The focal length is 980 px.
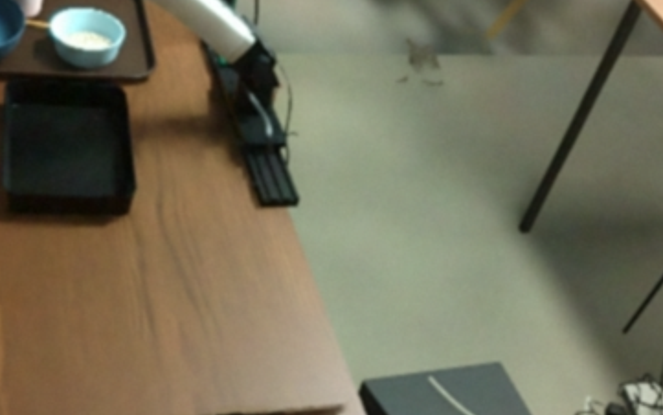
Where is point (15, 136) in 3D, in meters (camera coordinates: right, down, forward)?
(-0.478, -0.107, 1.476)

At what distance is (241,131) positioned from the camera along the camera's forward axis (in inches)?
61.04

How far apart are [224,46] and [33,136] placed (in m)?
0.322

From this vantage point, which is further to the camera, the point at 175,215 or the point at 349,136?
the point at 349,136

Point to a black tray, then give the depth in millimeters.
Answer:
[83, 169], 1455 millimeters

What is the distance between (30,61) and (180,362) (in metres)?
0.659

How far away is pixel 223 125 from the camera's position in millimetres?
1616

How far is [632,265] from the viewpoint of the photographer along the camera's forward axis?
2.815m

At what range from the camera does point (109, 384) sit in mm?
1183

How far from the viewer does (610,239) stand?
2880mm

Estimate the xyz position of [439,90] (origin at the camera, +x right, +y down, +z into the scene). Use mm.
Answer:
(356, -383, 3263)

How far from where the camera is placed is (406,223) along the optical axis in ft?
8.942

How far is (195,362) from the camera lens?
123.9 centimetres

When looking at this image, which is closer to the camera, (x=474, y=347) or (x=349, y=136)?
(x=474, y=347)

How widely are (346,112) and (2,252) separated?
1.848 meters

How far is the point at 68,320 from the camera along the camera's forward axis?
1243mm

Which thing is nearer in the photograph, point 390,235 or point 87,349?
point 87,349

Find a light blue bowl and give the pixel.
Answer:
(109, 24)

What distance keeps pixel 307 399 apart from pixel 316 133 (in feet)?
5.788
